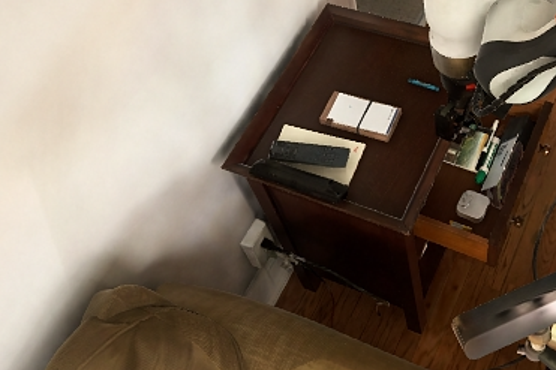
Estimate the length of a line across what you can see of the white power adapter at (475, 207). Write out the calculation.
True size ≈ 5.9 cm
Edges: (460, 199), (485, 212)
Size in the image = sqrt((485 - 460)^2 + (212 - 199)^2) = 28 px
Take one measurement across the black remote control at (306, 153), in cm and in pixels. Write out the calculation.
True size ≈ 17.4 cm
Edges: (269, 150), (348, 158)
Size in the image = sqrt((348 - 269)^2 + (158 - 150)^2) = 79 px
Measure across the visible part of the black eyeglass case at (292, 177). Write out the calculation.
True size ≈ 20.8 cm
Edges: (253, 164), (347, 195)
Size in the image = sqrt((347 - 253)^2 + (195 - 164)^2) = 99 px
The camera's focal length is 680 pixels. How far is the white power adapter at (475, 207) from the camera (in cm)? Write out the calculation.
Depth = focal length * true size / size in the image = 680 * 5.9 / 28 = 143.3 cm
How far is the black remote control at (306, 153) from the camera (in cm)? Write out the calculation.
Depth = focal length * true size / size in the image = 680 * 17.4 / 79 = 149.8 cm
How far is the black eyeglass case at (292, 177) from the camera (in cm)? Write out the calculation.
Depth = focal length * true size / size in the image = 680 * 20.8 / 99 = 142.9 cm
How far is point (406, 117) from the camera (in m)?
1.47
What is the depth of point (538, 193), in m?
2.07
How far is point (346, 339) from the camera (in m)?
1.20
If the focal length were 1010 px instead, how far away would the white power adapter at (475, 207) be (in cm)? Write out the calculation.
Depth = focal length * true size / size in the image = 1010 * 5.9 / 28 = 212.8 cm
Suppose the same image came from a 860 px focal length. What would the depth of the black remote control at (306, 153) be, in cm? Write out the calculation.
Depth = focal length * true size / size in the image = 860 * 17.4 / 79 = 189.4 cm
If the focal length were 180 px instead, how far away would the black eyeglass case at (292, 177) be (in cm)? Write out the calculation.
Depth = focal length * true size / size in the image = 180 * 20.8 / 99 = 37.8 cm
